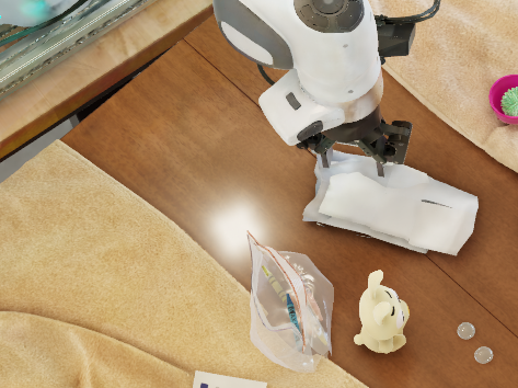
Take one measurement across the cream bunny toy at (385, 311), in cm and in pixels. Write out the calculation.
True span ≈ 5.4 cm
Edge pixels: (359, 308), (408, 315)
Apparent span = √((408 - 359)² + (315 - 308)²) = 49 px
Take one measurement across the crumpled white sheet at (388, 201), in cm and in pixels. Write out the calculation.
True span ≈ 19.1 cm
Edge pixels: (316, 182), (473, 225)
Apparent span = √((473 - 316)² + (225 - 182)²) = 163 px
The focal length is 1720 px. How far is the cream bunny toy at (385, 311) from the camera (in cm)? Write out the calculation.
Depth = focal length × true span / apparent span = 1720 × 5.4 / 49 = 189.6 cm
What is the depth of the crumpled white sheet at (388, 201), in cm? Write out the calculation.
Depth = focal length × true span / apparent span = 1720 × 19.1 / 163 = 201.5 cm
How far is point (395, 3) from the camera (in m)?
2.14
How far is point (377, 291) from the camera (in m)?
1.85
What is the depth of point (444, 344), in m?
1.92
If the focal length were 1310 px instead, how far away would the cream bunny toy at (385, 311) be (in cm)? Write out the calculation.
Depth = focal length × true span / apparent span = 1310 × 5.4 / 49 = 144.4 cm
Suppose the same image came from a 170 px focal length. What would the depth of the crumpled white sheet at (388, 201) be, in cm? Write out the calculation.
Depth = focal length × true span / apparent span = 170 × 19.1 / 163 = 19.9 cm
